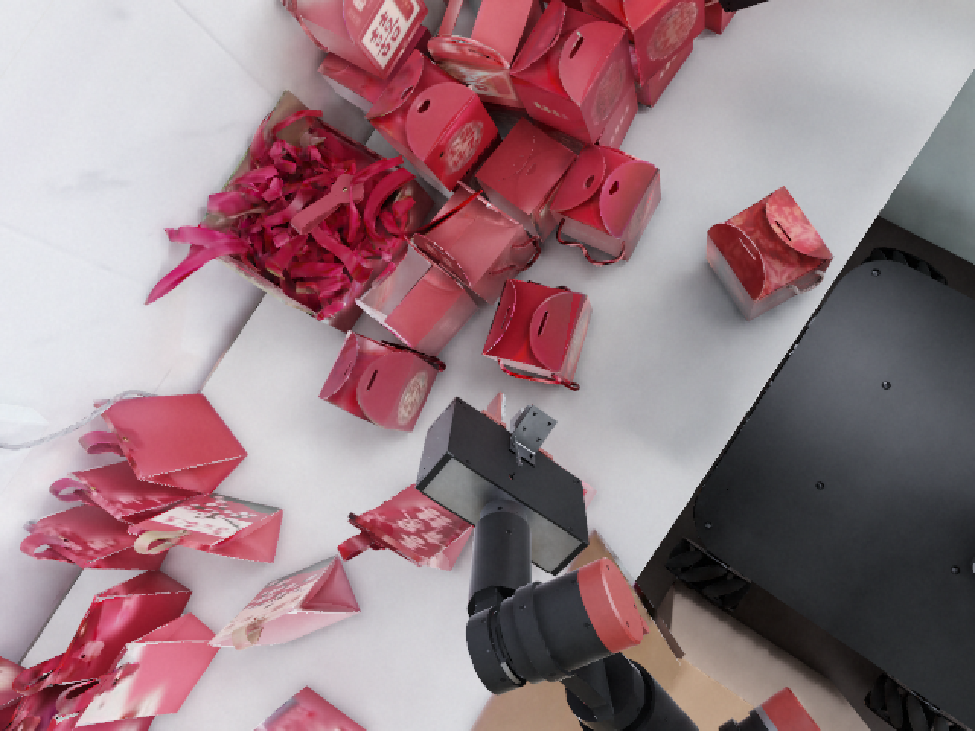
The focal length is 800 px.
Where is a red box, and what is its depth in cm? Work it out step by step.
Position in the image: (374, 390)
Edges: (364, 420), (399, 344)
Size in pixels = √((399 - 364)² + (420 - 344)²) = 84 px
Actual size ≈ 9.9 cm
Depth = focal length · actual size / size in pixels = 800 · 9.9 / 84 = 94.3 cm
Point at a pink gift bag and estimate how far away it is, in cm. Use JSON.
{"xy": [127, 687], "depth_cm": 90.2}
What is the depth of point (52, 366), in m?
0.854
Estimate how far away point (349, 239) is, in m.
0.893
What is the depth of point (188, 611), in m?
1.012
